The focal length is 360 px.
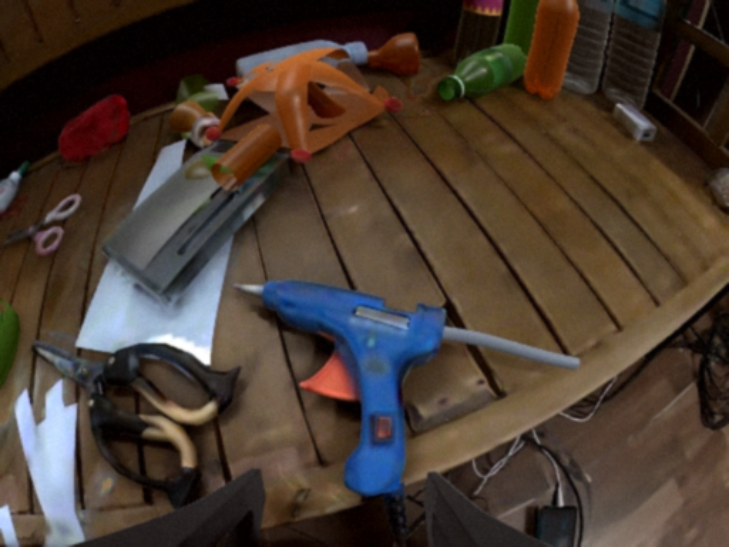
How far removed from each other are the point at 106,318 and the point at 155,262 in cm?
6.0

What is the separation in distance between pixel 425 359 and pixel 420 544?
0.395 metres

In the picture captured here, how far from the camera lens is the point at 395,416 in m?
0.155

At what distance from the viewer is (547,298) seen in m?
0.219

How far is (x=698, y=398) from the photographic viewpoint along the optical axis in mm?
473

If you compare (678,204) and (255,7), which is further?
(255,7)

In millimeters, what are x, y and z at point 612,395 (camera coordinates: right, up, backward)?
(418, -205, -487)

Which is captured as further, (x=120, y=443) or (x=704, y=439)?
(x=704, y=439)

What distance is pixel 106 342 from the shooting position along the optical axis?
202 mm

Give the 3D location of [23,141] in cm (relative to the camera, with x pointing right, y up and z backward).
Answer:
(-49.7, 19.2, -33.7)

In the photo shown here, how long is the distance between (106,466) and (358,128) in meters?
0.347

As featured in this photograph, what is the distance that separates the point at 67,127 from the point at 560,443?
0.819m

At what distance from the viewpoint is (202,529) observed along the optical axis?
0.197 feet

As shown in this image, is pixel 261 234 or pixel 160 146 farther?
pixel 160 146

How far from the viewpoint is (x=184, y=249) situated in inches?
9.01

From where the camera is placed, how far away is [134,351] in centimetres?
19.0

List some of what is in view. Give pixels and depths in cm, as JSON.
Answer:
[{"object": "green bottle", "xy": [474, 77], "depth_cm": 34.3}, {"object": "black handled scissors", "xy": [150, 426], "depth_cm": 16.3}, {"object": "blue hot glue gun", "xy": [378, 379], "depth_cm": 16.5}, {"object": "gray rectangular container", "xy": [160, 241], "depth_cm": 22.4}]

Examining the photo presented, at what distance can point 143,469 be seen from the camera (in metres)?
0.161
